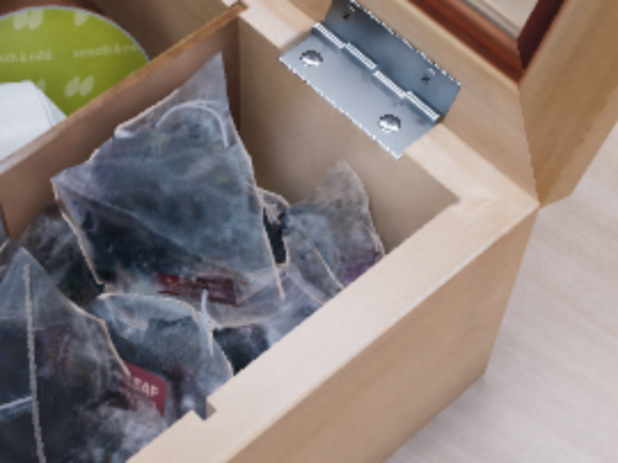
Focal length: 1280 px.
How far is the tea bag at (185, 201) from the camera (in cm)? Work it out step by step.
Actual span ≈ 3.9 cm
Edge pixels: (76, 231), (255, 182)
Span in the image = sqrt((255 - 76)^2 + (231 - 182)^2) = 186 px
Distance from the camera = focal length * actual span / span in the image = 1280 * 3.9 / 186 = 26.8 cm
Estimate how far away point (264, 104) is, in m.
0.298
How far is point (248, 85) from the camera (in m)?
0.299
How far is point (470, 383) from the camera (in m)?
0.312
